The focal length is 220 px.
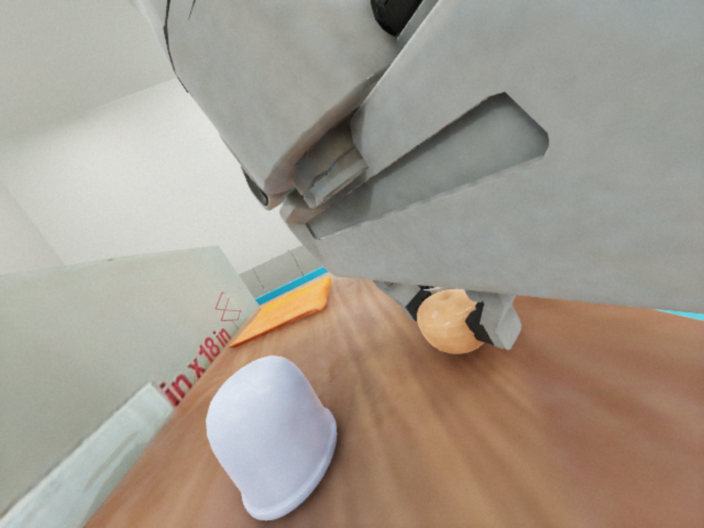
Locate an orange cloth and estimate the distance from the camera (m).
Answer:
[281,312], 0.344 m

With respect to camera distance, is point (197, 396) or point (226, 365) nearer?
point (197, 396)

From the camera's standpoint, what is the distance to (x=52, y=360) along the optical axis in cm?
15.6

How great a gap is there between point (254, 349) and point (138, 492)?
0.143 m

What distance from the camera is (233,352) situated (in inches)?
11.69

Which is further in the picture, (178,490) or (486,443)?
(178,490)

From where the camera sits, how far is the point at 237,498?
4.17 inches

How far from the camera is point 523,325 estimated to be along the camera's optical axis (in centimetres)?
12.9

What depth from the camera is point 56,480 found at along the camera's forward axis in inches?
5.17

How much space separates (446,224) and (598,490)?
8.8 cm

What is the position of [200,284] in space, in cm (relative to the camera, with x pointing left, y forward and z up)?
(25.6, 36.7, -3.4)

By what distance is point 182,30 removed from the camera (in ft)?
0.196

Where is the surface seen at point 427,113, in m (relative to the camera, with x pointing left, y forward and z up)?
(-0.018, 0.050, 0.035)

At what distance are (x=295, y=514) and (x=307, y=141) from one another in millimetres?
143

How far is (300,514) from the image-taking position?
0.291 ft

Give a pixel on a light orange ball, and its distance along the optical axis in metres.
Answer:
[459,339], 0.114 metres

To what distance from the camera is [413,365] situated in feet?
0.448

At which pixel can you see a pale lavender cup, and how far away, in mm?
(283, 408), 93 mm

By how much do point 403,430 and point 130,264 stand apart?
33.7 centimetres

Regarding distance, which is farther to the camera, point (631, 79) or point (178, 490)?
point (178, 490)
